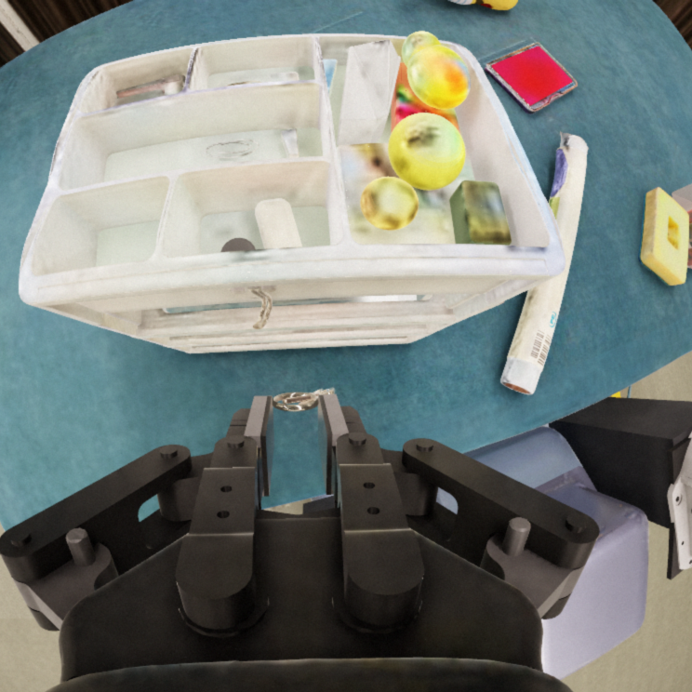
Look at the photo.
does the gripper need to shift left to line up with the small yellow toy near (392, 193) No.
Is the white small box near (373, 102) sitting left or right of the fingertips? right
Robot, how far are your fingertips from the long white cylinder near (549, 297), in cm? 31.2
From fingertips to the round yellow toy near (438, 164), what's the distance, in cm? 11.7
